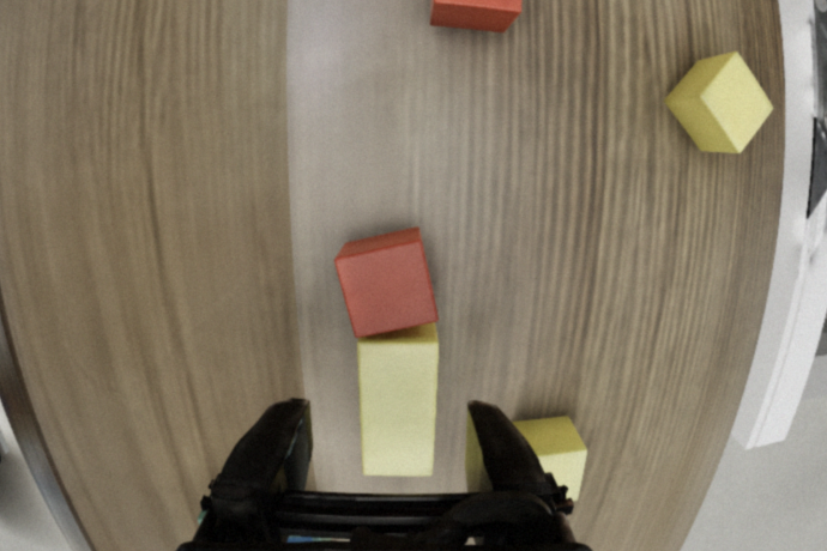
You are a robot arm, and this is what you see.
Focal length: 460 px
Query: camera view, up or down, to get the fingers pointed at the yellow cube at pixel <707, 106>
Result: Up
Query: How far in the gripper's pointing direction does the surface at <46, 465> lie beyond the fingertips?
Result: 3.8 cm
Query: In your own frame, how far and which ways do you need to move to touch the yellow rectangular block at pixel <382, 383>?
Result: Left: 0.2 cm, then up: 1.2 cm, then forward: 1.0 cm
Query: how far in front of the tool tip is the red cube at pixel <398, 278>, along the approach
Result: 1.0 cm
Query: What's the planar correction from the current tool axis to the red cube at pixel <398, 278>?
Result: Right: 0.4 cm, then up: 5.1 cm
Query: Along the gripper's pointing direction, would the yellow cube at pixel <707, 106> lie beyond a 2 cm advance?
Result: No
